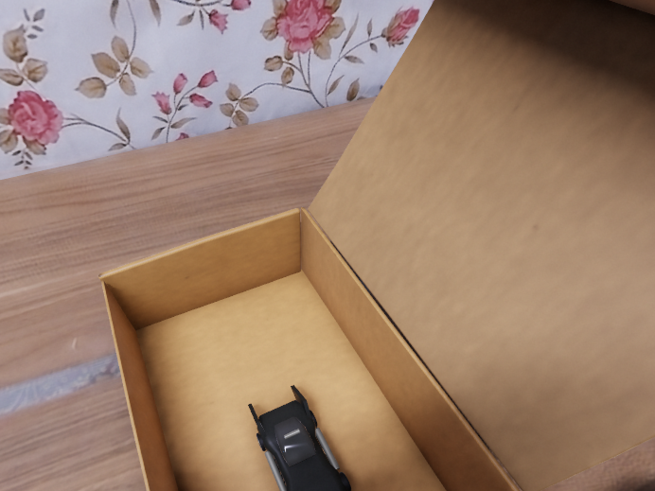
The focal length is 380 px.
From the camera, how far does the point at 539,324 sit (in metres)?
0.158

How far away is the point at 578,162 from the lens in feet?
0.530

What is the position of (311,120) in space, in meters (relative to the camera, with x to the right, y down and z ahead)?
(-0.028, -0.135, 0.480)

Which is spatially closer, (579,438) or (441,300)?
(579,438)

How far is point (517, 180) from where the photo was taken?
175 millimetres

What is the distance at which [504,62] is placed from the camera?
0.616 feet

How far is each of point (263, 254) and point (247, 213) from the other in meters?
0.098

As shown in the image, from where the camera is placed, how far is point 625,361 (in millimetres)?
139

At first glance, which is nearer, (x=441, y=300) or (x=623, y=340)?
(x=623, y=340)

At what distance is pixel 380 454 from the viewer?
209 mm

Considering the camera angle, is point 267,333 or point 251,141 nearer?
point 267,333

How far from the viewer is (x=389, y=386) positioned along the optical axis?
225 mm

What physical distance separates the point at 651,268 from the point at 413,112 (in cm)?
12.2

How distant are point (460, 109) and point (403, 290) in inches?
3.39

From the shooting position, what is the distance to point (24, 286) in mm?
276

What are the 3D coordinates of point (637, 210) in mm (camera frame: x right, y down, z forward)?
(99, -7, 147)

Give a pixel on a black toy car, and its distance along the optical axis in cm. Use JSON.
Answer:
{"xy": [303, 463], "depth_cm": 19.0}

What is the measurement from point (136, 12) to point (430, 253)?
1.132 feet
